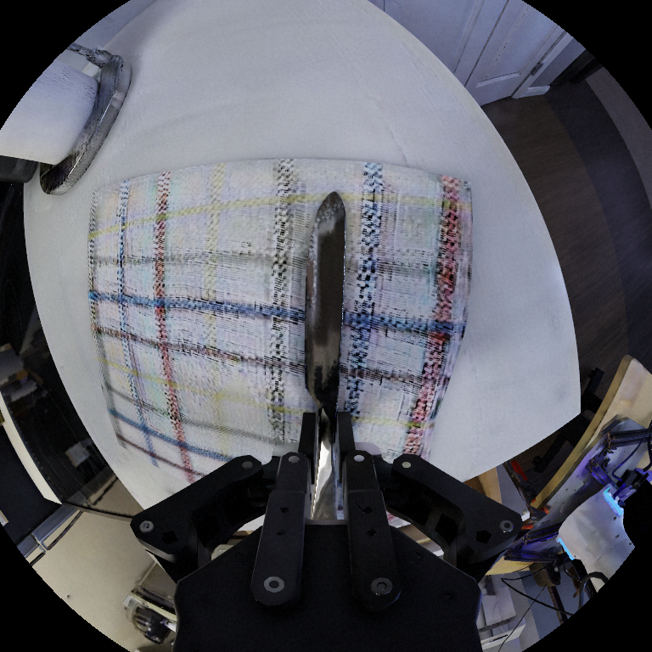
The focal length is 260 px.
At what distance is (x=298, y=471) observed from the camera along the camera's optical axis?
3.51 inches

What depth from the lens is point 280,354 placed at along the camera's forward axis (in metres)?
0.146

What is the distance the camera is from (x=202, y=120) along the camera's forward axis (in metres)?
0.124

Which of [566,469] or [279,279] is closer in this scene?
[279,279]

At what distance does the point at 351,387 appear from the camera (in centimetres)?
14.3

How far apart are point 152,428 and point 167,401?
45mm

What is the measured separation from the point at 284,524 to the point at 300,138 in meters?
0.174

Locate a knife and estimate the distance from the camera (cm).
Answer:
(323,242), 12.5 cm

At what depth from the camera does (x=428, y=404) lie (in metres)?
0.137

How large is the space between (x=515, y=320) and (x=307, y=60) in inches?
8.20

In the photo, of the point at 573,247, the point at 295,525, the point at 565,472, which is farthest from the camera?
the point at 573,247

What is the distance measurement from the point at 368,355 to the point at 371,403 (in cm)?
2.9

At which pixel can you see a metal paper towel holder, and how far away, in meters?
(84, 154), 0.125 meters

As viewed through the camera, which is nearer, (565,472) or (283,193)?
(283,193)

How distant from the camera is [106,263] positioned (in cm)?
15.4

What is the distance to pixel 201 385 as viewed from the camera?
6.25 inches

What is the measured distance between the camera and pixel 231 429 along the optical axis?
0.163 metres

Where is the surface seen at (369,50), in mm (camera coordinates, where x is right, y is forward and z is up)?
(28, 100, 177)

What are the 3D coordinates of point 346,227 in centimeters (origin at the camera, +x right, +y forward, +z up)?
(1.0, 12.5, 5.0)
